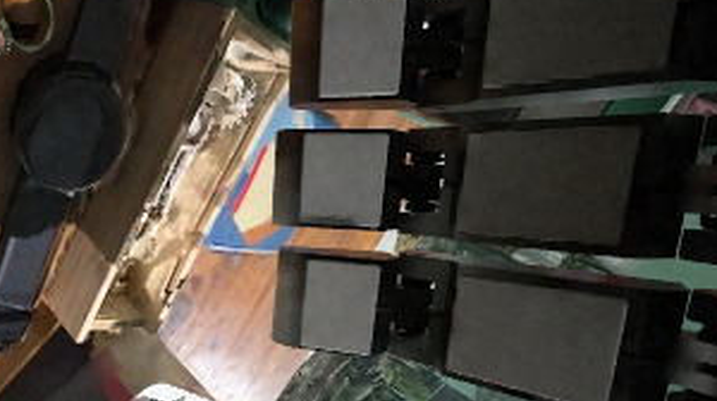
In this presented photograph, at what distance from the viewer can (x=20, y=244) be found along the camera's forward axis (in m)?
0.157

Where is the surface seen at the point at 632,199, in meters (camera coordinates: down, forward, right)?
(0.002, 0.129, 0.053)

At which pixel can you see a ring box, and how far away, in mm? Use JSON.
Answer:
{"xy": [154, 165], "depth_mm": 171}

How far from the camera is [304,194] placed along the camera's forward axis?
0.138 metres

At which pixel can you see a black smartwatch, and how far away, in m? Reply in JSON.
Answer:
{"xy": [75, 122], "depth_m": 0.151}

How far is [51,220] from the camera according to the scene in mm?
166

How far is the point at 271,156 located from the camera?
0.248 metres

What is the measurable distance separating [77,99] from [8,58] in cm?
2.6

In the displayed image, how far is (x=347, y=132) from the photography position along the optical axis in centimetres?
14.1

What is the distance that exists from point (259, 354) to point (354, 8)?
13.57 inches

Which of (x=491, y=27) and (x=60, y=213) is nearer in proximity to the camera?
(x=491, y=27)

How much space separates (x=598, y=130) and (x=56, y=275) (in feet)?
0.654

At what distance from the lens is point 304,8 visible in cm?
13.7

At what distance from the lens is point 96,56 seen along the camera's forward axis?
6.24 inches

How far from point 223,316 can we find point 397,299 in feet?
0.715

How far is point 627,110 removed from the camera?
249 millimetres

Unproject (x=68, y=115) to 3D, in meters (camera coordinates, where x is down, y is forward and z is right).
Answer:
(-0.032, 0.148, -0.105)
